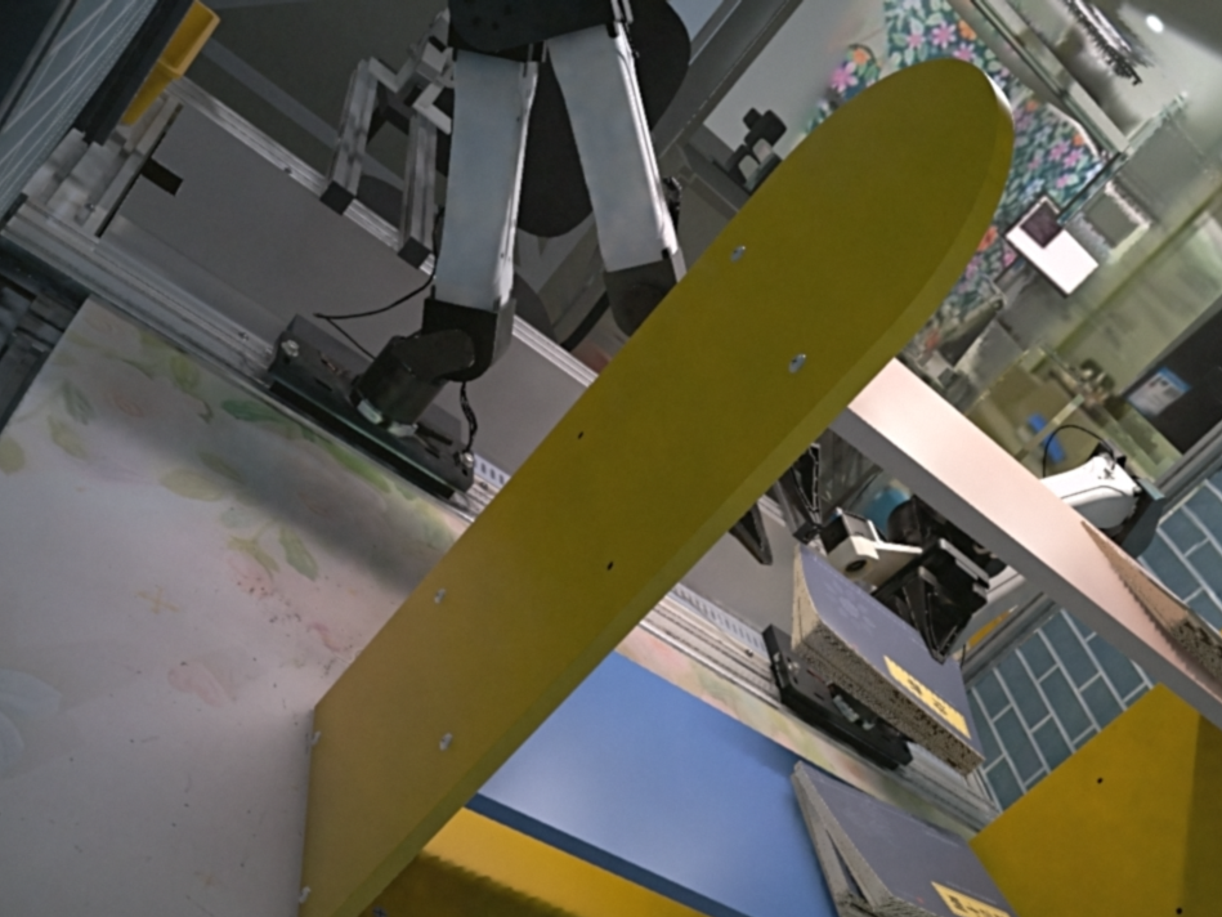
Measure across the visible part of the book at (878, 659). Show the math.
Real size ~ 18.9 cm
Endpoints: (793, 594), (977, 734)
Size in the image = sqrt((977 - 793)**2 + (734 - 594)**2) = 231 px
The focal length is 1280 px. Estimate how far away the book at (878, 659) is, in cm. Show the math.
Depth = focal length * real size / size in the image = 1280 * 18.9 / 231 = 104.7 cm
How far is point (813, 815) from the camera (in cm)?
86.1
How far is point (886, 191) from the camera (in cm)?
57.4
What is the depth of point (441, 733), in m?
0.663
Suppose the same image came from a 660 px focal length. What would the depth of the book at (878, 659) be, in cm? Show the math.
Depth = focal length * real size / size in the image = 660 * 18.9 / 231 = 54.0 cm
